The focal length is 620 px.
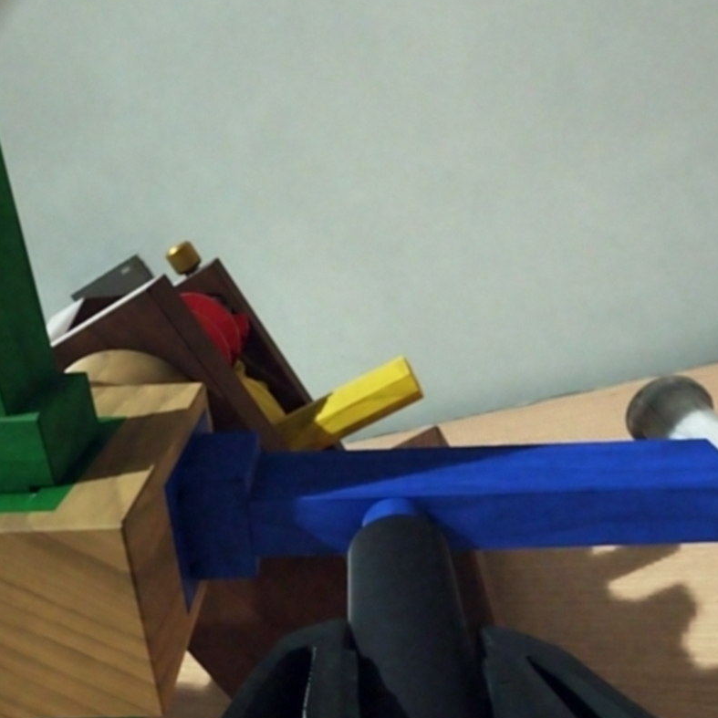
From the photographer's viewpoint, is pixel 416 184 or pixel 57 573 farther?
pixel 416 184

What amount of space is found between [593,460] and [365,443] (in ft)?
1.159

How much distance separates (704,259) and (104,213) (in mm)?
369

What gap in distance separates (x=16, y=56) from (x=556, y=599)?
43.0 cm

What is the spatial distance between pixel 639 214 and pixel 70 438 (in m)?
0.281

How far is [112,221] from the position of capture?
0.434 m

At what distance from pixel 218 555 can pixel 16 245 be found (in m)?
0.048

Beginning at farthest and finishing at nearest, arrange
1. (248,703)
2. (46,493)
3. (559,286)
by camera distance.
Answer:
(559,286) → (46,493) → (248,703)

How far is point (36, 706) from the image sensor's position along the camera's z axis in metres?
0.072

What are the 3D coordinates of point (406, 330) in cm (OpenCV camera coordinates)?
(2.9, -1.7, 38.0)

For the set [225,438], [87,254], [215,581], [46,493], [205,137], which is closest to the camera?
[46,493]

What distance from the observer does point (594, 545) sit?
3.43 inches

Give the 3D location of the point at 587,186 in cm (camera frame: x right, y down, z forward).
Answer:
(10.6, -7.9, 29.3)

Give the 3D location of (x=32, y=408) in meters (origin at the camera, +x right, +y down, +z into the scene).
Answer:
(-0.037, 0.006, 0.070)

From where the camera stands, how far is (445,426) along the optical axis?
0.400 metres

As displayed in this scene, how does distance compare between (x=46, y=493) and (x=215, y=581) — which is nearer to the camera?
(x=46, y=493)

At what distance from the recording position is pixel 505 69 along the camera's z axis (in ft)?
0.924

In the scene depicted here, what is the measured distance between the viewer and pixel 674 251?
293 mm

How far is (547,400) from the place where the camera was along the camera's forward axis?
0.362m

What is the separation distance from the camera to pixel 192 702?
29.4 centimetres

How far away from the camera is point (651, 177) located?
11.04 inches

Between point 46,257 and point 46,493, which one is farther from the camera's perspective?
point 46,257

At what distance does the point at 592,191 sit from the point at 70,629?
0.942 ft
